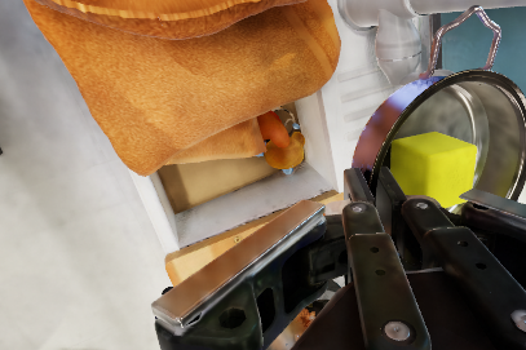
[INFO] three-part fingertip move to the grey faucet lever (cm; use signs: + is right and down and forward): [+4, -5, +11]
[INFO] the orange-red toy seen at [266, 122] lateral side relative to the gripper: left
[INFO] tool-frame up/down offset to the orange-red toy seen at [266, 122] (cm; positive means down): +2
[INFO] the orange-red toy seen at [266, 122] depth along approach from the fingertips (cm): 19
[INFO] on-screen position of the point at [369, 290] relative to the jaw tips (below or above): below
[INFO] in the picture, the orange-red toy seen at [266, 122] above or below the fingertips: above
